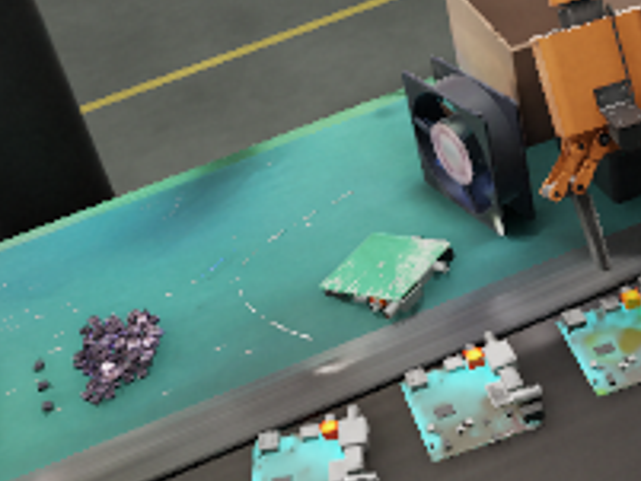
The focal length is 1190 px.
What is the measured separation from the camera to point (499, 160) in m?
1.06

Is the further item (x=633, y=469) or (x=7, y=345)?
(x=7, y=345)

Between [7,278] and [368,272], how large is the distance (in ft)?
1.29

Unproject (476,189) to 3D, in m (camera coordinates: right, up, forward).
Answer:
(0.150, 0.049, 1.137)

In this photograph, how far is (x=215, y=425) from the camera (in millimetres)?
995

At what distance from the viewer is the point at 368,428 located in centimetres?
96.2

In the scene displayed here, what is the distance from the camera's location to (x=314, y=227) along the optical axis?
1183 millimetres

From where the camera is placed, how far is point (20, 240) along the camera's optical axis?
1.29 m

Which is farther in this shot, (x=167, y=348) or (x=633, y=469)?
(x=167, y=348)

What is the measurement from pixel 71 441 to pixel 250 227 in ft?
0.98

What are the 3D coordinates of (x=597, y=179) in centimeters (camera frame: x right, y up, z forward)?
(26.1, 5.7, 111.6)

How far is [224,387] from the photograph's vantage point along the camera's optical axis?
1030 millimetres

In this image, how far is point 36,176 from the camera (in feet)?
4.31

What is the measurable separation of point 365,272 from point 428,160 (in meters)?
0.15

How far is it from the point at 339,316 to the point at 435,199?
18.1cm

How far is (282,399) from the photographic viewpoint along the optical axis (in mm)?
1000
